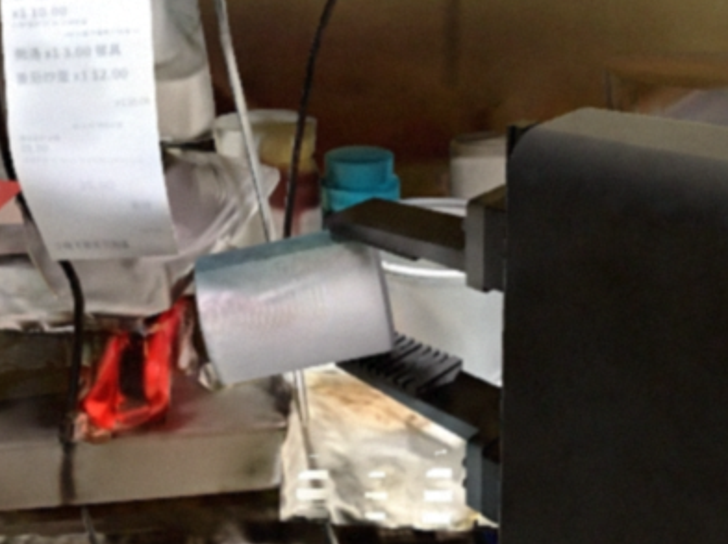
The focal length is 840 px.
Quick one: is the light grey cylinder at pixel x=293, y=300 under 9 centimetres wide?
A: Yes
B: No
A
distance from camera to the black cable at pixel x=78, y=296?
A: 10.6 centimetres
B: 20.0 centimetres
C: 38.0 centimetres
D: 5.6 centimetres
C
Which of the light grey cylinder at pixel x=293, y=300 and the white printed receipt at pixel x=99, y=119 is the camera farther from?
A: the light grey cylinder
B: the white printed receipt
B
Checking: how far is the long thin grey strip at pixel x=269, y=222 from my camera right now?
A: 38.6 centimetres
B: 94.5 centimetres
C: 147.8 centimetres
D: 60.4 centimetres
A
